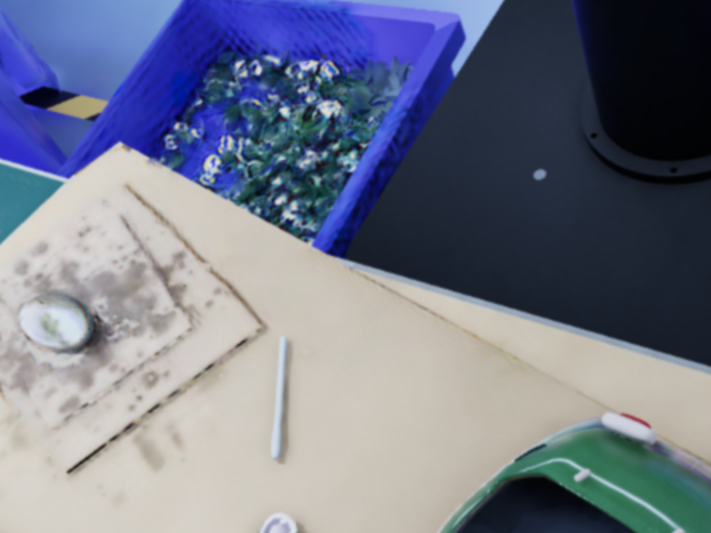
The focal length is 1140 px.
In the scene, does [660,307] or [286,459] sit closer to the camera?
[286,459]

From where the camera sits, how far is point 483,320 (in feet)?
1.91

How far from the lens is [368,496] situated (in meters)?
0.54

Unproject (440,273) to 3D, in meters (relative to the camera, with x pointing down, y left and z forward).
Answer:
(0.007, -0.079, 1.040)

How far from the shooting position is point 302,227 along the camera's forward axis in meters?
1.34

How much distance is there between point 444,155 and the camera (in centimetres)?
112.5

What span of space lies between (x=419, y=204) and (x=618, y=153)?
0.639 ft

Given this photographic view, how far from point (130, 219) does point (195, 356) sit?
0.12 meters

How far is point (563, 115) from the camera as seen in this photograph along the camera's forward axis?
3.623ft

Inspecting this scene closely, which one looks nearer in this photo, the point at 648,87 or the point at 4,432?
the point at 4,432

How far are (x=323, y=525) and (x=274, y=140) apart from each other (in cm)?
96.4

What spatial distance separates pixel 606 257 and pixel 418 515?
514mm

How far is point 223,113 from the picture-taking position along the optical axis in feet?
4.99

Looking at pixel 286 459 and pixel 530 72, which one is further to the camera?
pixel 530 72

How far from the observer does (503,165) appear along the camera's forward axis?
109.2 centimetres

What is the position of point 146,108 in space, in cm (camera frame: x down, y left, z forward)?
(-20.2, 26.7, 149.1)

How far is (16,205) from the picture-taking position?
0.76m

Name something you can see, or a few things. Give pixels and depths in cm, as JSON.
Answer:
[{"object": "stained cardboard square", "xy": [190, 280], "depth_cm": 66.2}]
